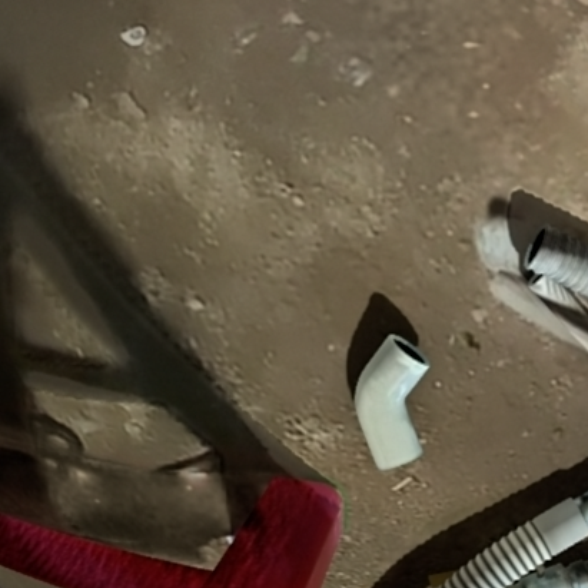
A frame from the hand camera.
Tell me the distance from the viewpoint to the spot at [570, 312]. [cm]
~33.9 centimetres
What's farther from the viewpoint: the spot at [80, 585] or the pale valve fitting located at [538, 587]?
the pale valve fitting located at [538, 587]
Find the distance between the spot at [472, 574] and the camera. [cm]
~35.5 centimetres
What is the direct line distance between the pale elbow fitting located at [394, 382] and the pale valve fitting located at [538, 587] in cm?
~23.0 centimetres
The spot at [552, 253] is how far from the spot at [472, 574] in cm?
~25.0 centimetres
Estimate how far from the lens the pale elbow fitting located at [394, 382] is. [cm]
~34.7 centimetres
